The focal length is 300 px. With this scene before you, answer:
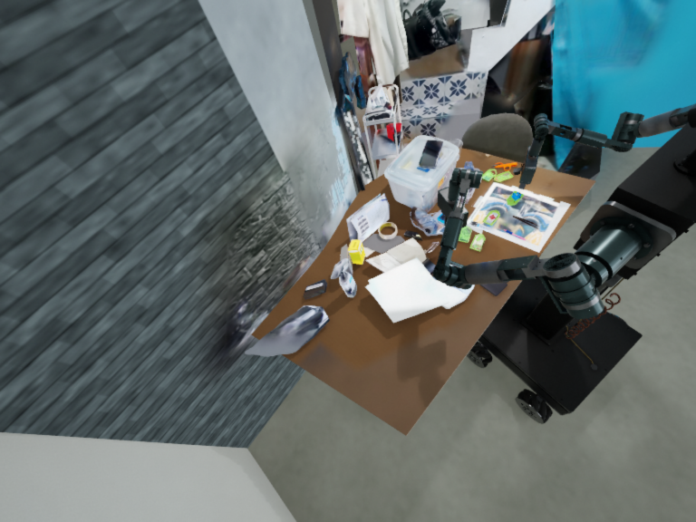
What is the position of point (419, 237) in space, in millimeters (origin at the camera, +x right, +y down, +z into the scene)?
(339, -110, 1450)

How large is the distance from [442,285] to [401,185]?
49.9cm

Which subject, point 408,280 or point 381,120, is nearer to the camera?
point 408,280

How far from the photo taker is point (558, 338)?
1.555 meters

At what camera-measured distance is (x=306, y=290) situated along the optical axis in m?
1.402

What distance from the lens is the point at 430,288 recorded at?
1272 millimetres

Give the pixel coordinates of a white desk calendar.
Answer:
(374, 212)

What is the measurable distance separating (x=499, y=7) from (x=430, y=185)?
6.016 ft

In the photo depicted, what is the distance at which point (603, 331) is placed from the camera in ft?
5.026

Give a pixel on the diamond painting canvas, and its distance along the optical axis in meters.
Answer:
(539, 207), 1.425 meters

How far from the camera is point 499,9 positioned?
2180mm

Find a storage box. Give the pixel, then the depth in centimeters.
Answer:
(407, 160), 148.9 centimeters

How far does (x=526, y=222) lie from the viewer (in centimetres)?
139.0

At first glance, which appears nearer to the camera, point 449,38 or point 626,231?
point 626,231

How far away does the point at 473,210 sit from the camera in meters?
1.490

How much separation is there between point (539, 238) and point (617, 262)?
0.678 m

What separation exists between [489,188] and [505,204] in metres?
0.121

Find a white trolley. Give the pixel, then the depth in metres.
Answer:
(379, 149), 1.974 metres

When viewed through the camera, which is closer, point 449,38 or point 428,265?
point 428,265

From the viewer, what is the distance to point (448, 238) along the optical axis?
3.265 ft

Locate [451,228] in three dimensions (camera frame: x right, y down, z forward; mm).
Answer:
(340, -105, 996)

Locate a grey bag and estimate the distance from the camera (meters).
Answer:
[311,315], 1.297 meters
